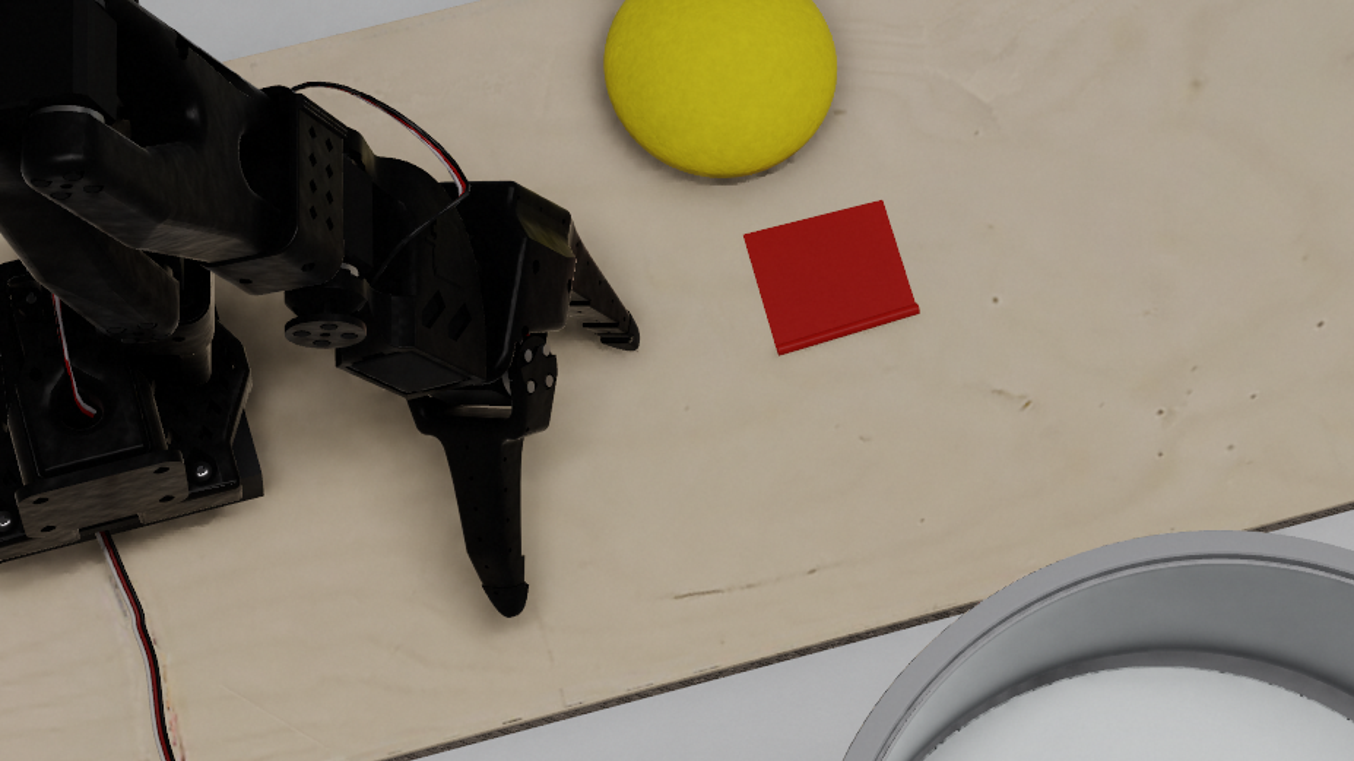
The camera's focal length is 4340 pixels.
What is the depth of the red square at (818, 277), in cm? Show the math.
Physical span ≈ 4.9 cm
Endpoints: (761, 295), (899, 253)
Span in pixels = sqrt((899 - 761)^2 + (295 - 253)^2) = 144 px
Distance = focal length * physical span / span in pixels = 4340 * 4.9 / 144 = 147.7 cm
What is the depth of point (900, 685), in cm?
116.8
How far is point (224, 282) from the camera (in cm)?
142.1
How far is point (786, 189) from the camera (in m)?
1.446
